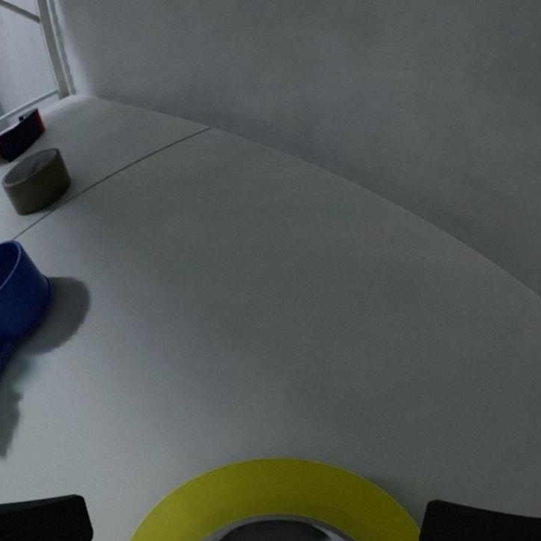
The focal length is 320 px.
Distance (the spot at (x=194, y=492), the spot at (x=92, y=121)) (inches): 26
the spot at (x=308, y=405) ↔ the spot at (x=104, y=205) distance (inches): 11
the spot at (x=315, y=440) to the spot at (x=139, y=138) straight line (inches): 18
the spot at (x=92, y=121) camera range (inches): 21
the spot at (x=308, y=405) depth estimate (inches): 7
